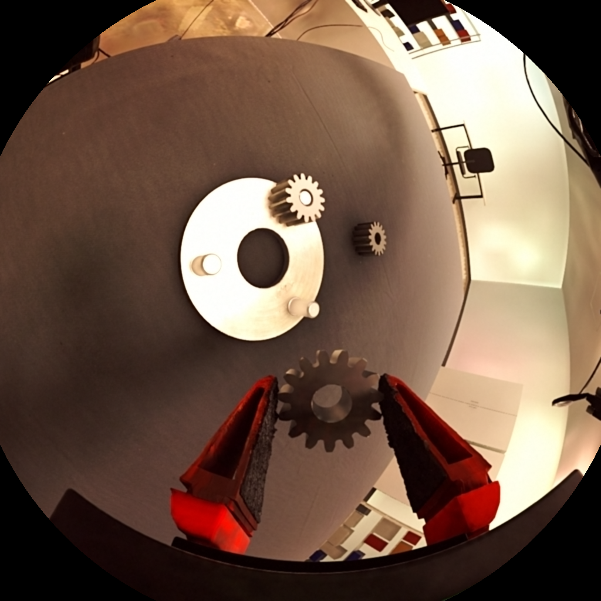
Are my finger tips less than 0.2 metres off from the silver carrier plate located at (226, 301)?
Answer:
Yes
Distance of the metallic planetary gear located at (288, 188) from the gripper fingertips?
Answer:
Approx. 0.144 metres
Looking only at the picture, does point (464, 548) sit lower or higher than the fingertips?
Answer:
Lower
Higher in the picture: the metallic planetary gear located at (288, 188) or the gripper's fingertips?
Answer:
The metallic planetary gear located at (288, 188)
